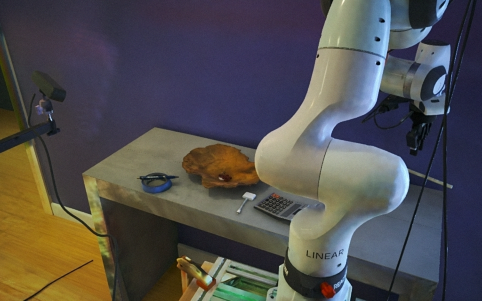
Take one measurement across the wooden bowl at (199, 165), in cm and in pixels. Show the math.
True span ≈ 24.9 cm
Edge pixels: (185, 170), (253, 162)
Span in the image = sqrt((253 - 185)^2 + (170 - 162)^2) = 68 px
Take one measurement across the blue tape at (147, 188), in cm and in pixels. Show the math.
True span ≈ 9.9 cm
Edge pixels: (142, 186), (171, 185)
Span in the image = sqrt((171 - 142)^2 + (186 - 185)^2) = 29 px
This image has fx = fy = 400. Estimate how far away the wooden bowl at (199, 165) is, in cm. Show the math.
Depth = focal length * true span / span in the image = 400 * 24.9 / 68 = 146.5 cm
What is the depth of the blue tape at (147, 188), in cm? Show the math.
Depth = focal length * true span / span in the image = 400 * 9.9 / 29 = 136.6 cm
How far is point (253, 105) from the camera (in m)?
1.54
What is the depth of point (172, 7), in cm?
149.3
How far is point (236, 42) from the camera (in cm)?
145.1
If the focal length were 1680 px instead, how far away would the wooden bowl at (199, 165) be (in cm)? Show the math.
Depth = focal length * true span / span in the image = 1680 * 24.9 / 68 = 615.2 cm
